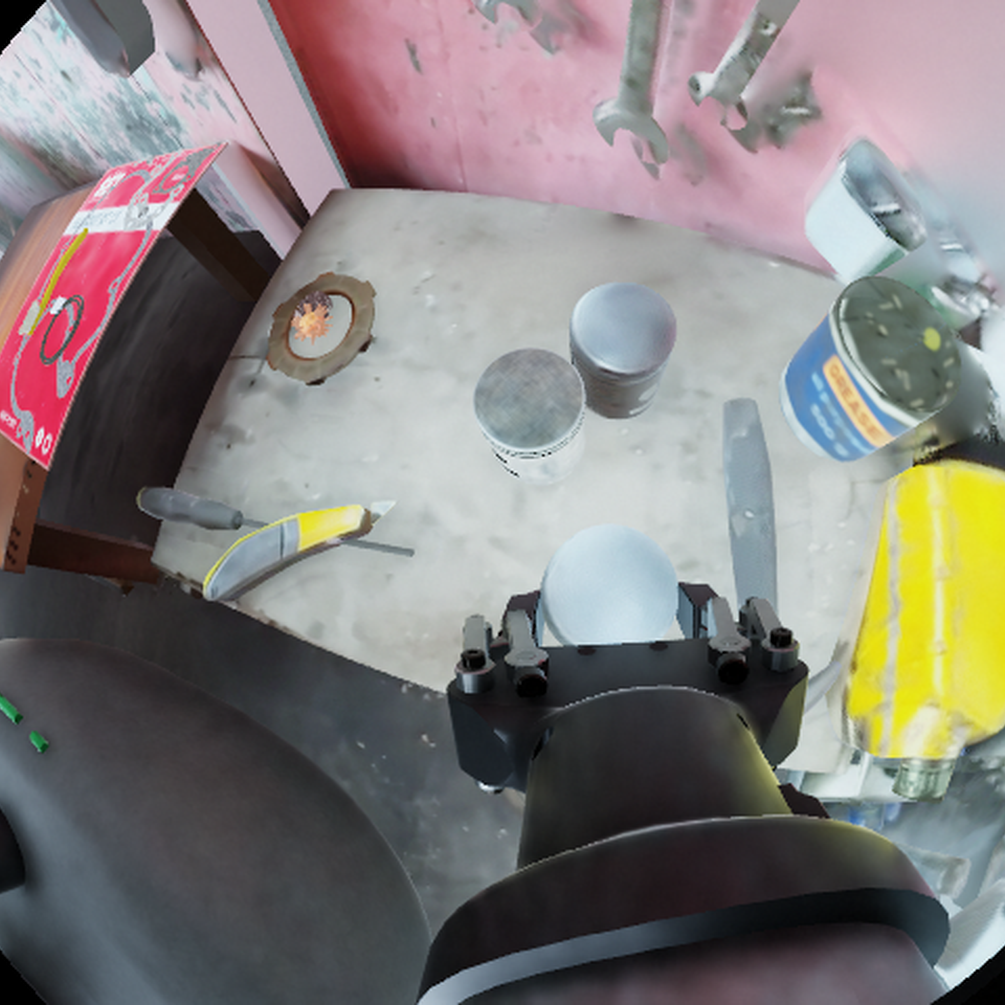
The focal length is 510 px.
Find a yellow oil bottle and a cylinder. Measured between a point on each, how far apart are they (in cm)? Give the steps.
Yellow oil bottle: at (924, 666), depth ≈ 24.5 cm
Cylinder: at (514, 403), depth ≈ 23.9 cm
Gap in the image plane ≈ 28.2 cm
Depth gap = 24.5 − 23.9 = 0.6 cm
Total distance = √(gap in the image plane² + depth gap²) = √(28.2² + 0.6²) = 28.2 cm
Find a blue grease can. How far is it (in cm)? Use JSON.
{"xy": [842, 367], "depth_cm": 23.1}
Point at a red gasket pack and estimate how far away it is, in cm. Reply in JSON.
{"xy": [107, 248], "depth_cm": 25.9}
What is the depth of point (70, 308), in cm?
24.6
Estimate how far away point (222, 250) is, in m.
0.40
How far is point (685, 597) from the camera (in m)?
0.19
